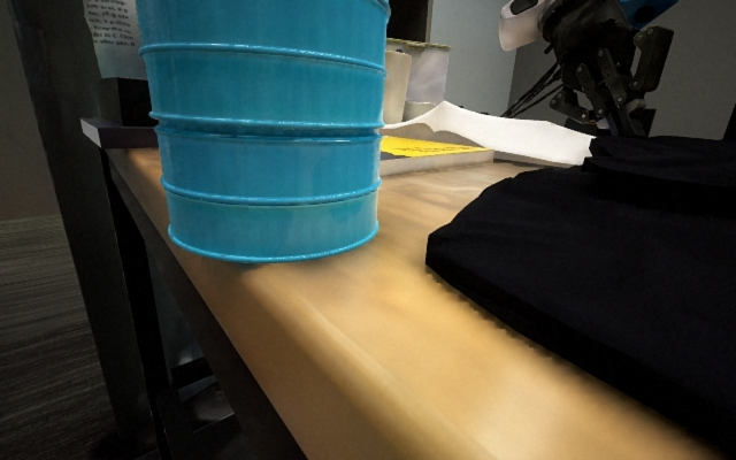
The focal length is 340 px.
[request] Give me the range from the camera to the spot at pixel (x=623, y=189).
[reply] Approximately 7.0 inches.
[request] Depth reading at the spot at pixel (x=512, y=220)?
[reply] The camera is 4.6 inches from the spot at pixel (x=512, y=220).
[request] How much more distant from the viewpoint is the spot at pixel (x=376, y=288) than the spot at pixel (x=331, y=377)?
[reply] Depth difference is 0.9 inches.
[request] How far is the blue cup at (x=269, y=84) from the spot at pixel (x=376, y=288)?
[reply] ~2.2 inches
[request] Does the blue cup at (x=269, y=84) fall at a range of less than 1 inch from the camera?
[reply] no
